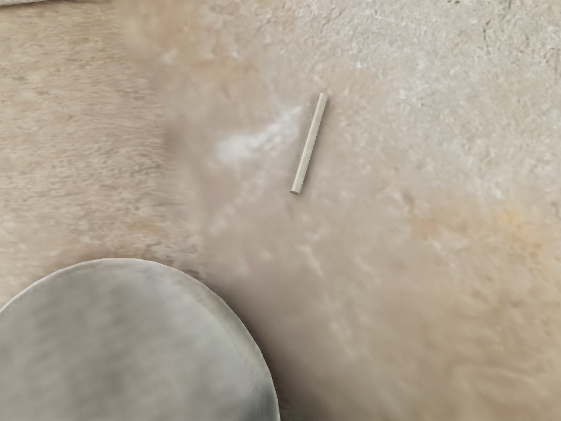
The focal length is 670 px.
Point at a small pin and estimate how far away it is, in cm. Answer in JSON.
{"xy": [317, 114], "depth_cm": 26.9}
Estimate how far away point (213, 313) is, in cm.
21.7
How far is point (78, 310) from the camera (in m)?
0.221
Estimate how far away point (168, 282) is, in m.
0.222
